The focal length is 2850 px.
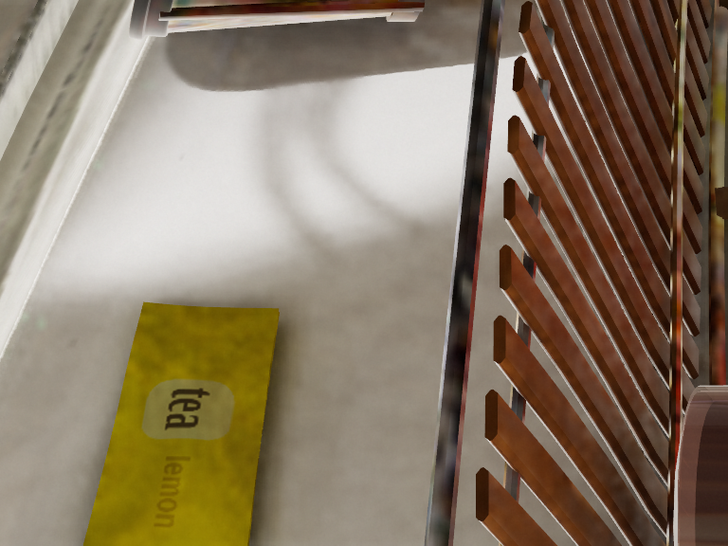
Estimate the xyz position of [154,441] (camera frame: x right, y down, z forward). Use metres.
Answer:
(-0.038, 0.030, 0.513)

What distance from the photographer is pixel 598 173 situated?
491 mm

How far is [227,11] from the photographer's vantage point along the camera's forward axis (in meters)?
0.559

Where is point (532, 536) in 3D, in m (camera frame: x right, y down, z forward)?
(0.024, 0.038, 0.411)

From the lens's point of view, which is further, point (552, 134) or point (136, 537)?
point (136, 537)

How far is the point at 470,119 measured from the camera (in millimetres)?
436

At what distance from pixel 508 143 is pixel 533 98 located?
16mm

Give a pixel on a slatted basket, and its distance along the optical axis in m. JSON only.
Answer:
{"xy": [642, 114], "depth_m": 0.530}

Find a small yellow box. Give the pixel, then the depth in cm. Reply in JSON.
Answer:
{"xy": [166, 402], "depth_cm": 51.9}

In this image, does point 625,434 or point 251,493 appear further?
point 251,493

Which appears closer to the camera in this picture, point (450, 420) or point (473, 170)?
point (450, 420)

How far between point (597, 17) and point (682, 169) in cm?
4.4

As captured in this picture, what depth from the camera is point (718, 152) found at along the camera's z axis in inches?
22.47

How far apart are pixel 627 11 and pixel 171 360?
10.7 centimetres

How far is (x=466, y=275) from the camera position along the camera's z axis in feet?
1.353

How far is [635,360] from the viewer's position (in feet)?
1.606

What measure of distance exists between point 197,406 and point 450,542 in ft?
0.468

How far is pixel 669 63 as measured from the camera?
1.830 feet

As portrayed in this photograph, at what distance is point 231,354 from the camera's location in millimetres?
527
